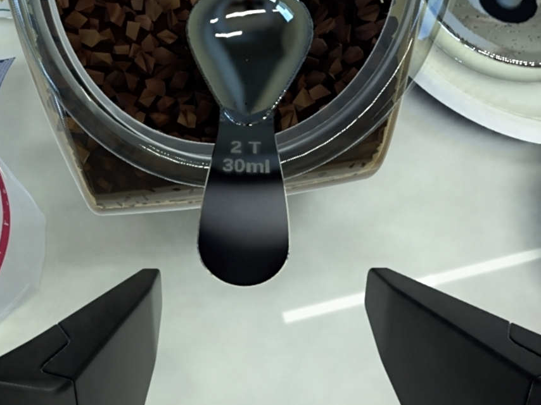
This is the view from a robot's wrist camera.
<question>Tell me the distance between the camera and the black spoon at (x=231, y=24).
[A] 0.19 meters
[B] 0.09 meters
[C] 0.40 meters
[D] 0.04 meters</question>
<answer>A</answer>
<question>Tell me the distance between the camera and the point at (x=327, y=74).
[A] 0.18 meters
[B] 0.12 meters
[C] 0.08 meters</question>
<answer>A</answer>
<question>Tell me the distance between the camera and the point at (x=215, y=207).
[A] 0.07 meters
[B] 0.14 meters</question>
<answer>B</answer>
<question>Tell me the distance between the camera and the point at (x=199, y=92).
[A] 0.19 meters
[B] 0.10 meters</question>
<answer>A</answer>
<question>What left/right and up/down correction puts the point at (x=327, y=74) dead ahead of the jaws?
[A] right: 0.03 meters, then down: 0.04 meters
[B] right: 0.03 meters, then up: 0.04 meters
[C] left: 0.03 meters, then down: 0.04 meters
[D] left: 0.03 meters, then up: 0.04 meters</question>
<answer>B</answer>
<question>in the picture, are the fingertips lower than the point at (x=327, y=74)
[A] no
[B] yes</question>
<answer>B</answer>
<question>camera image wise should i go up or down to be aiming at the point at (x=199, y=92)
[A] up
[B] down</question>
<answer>A</answer>
